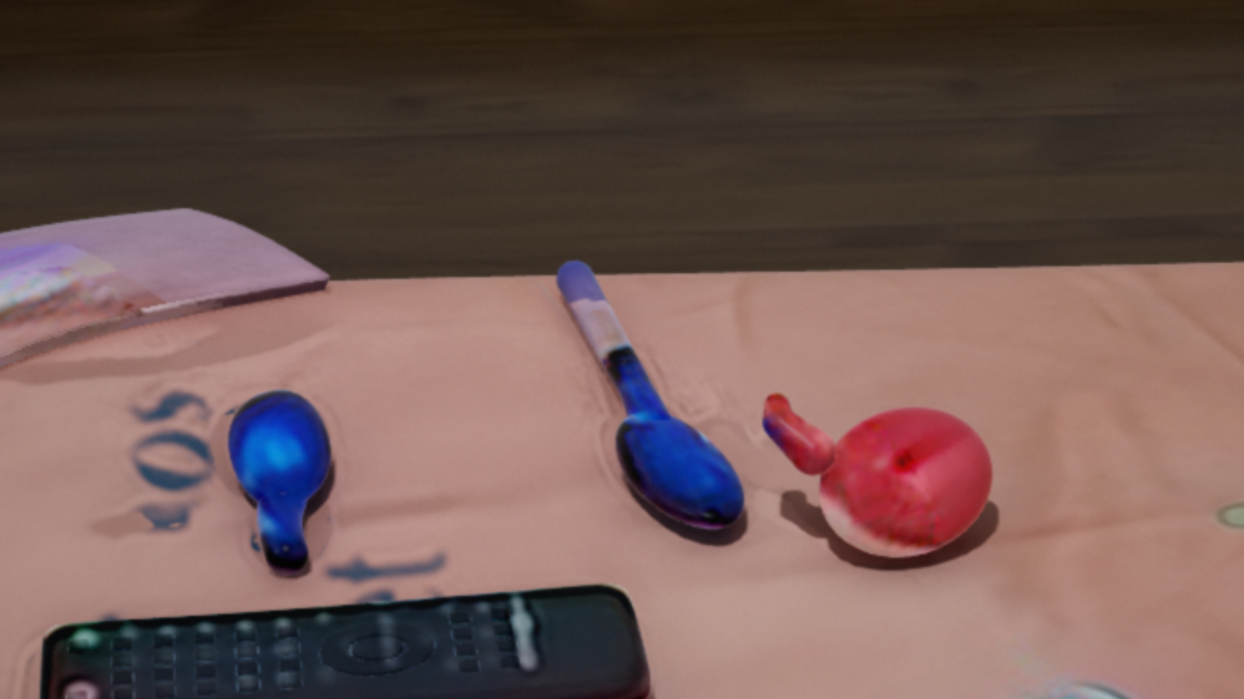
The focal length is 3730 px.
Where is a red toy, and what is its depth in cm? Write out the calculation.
Pixel: (864, 477)
Endpoints: (800, 472), (990, 489)
Size in the image = sqrt((990 - 800)^2 + (489 - 472)^2) = 191 px
Physical size: about 5.9 cm
Depth = focal length * physical size / size in the image = 3730 * 5.9 / 191 = 115.2 cm
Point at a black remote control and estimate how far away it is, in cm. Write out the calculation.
Pixel: (181, 663)
Endpoints: (40, 698), (646, 654)
Size in the image = sqrt((646 - 40)^2 + (698 - 654)^2) = 608 px
Physical size: about 16.7 cm
Depth = focal length * physical size / size in the image = 3730 * 16.7 / 608 = 102.5 cm
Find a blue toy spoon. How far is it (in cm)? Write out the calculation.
Pixel: (272, 428)
Endpoints: (248, 494), (330, 464)
Size in the image = sqrt((330 - 248)^2 + (494 - 464)^2) = 87 px
Physical size: about 2.8 cm
Depth = focal length * physical size / size in the image = 3730 * 2.8 / 87 = 120.0 cm
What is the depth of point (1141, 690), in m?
1.054
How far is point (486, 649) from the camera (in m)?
1.049
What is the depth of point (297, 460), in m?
1.144
